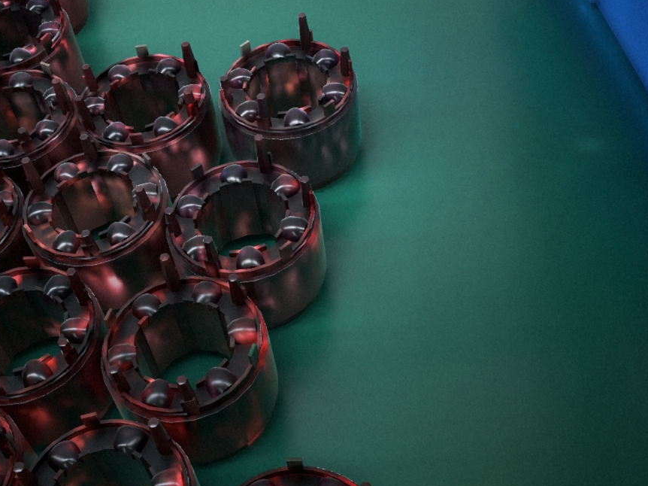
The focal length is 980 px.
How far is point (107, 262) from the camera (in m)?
0.306
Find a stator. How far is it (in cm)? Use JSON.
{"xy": [140, 335], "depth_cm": 28.9}
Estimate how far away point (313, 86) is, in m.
0.357
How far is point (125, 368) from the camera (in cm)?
27.8
